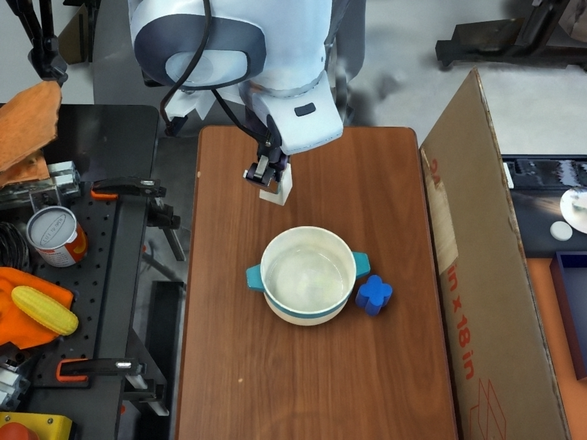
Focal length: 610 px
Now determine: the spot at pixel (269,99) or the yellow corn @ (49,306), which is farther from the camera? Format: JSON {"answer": "yellow corn @ (49,306)"}
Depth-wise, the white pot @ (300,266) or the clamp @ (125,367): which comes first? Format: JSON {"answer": "clamp"}
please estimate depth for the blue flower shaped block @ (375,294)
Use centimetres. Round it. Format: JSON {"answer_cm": 79}
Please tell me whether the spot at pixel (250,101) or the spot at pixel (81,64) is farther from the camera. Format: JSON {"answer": "spot at pixel (81,64)"}
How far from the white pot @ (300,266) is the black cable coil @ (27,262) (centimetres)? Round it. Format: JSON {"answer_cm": 37}
